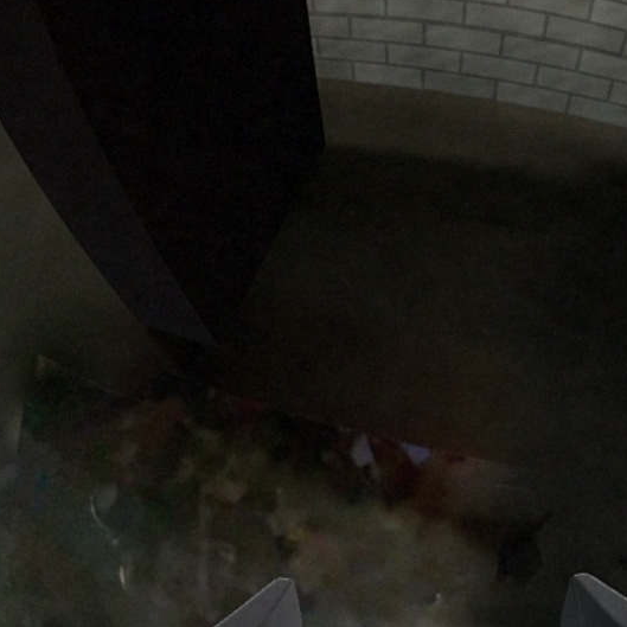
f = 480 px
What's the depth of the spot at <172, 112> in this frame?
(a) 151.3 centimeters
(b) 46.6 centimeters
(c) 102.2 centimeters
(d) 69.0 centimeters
(d) 69.0 centimeters
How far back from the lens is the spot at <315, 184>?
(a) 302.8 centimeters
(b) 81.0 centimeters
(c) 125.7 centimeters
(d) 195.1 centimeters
(c) 125.7 centimeters
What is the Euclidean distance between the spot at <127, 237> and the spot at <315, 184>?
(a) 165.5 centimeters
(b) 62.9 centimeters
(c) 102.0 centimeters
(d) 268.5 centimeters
(b) 62.9 centimeters
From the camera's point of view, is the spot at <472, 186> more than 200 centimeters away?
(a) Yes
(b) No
(b) No
